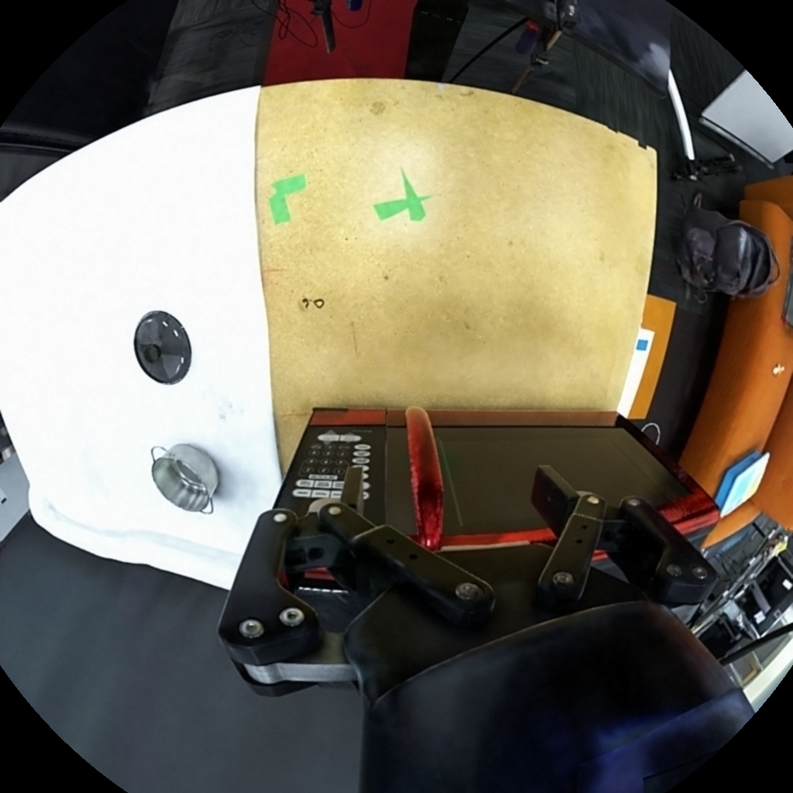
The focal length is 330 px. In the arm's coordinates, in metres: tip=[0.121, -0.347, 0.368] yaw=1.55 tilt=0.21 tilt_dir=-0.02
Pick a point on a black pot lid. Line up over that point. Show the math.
Black pot lid: at (170, 337)
Spot straight below the gripper: (413, 335)
Gap right in the picture ≈ -0.357 m
Gap up in the picture ≈ 0.010 m
Picture right, in the arm's axes = (cos(yaw), sin(yaw)) = (cos(1.55), sin(1.55)) = (0.021, 1.000)
Picture up, in the arm's axes = (-sin(yaw), cos(yaw)) = (-1.000, 0.021)
Move = gap right * picture right + gap up * picture up = -0.357 * (0.021, 1.000) + 0.010 * (-1.000, 0.021) = (-0.017, -0.357) m
Goal = tip + move = (0.121, -0.347) + (-0.017, -0.357) = (0.104, -0.704) m
Distance to move = sqrt((-0.017)^2 + (-0.357)^2) = 0.357 m
Lined up already (within 0.02 m)? 0.357 >= 0.02, so no
